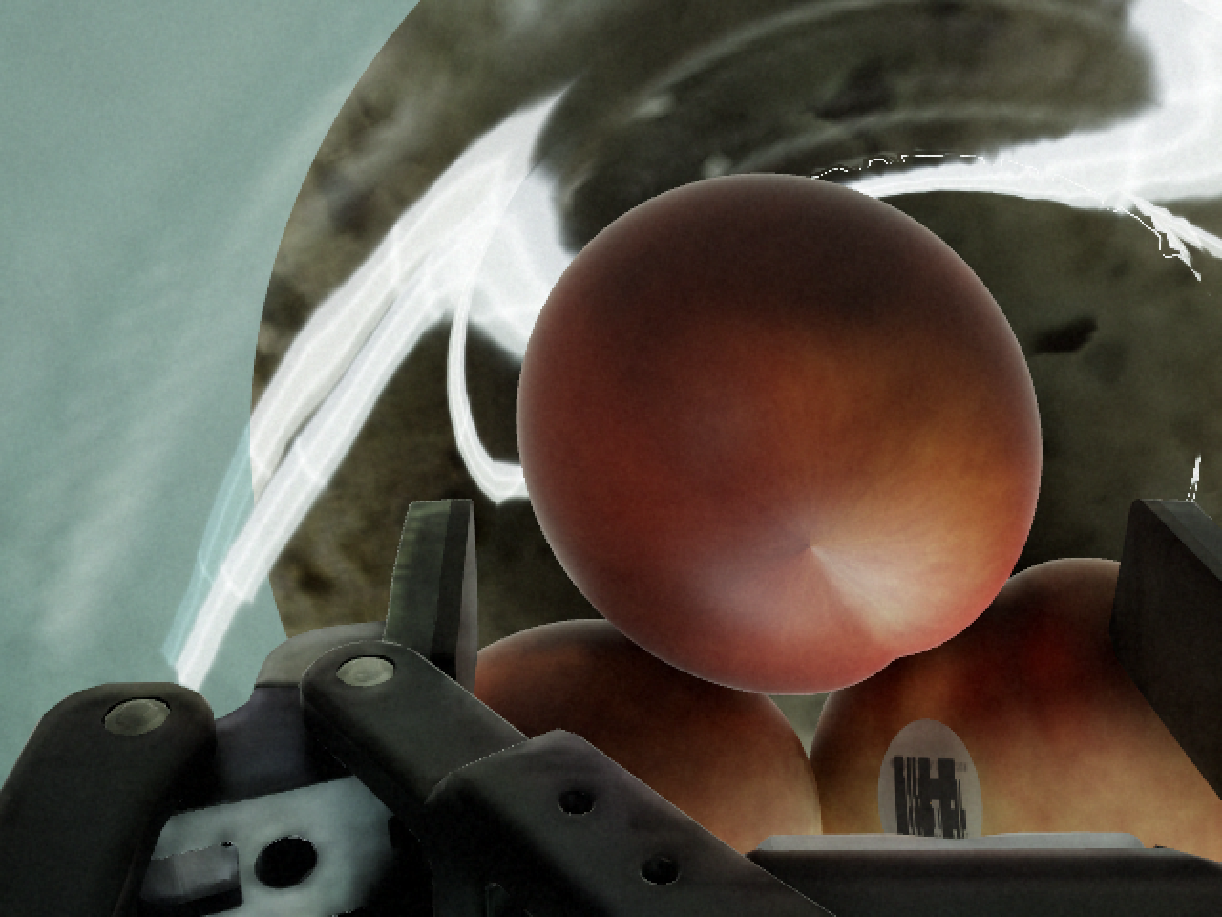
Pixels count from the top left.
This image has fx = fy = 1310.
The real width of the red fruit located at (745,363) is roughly 6 centimeters.
